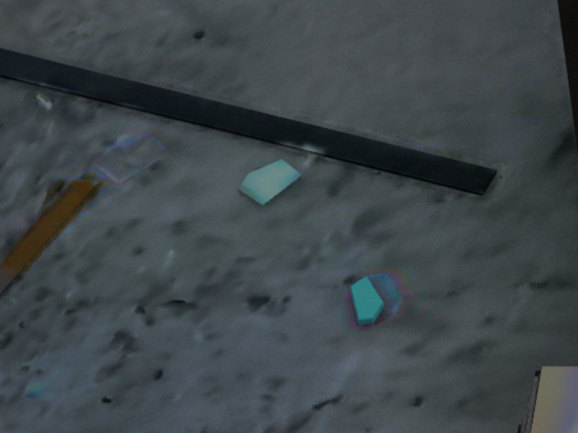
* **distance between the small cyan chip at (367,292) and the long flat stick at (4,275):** 0.4 metres
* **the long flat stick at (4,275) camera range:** 2.2 metres
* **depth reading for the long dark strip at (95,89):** 2.4 metres
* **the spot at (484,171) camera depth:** 2.3 metres
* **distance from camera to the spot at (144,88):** 2.4 metres
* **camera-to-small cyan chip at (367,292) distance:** 2.1 metres
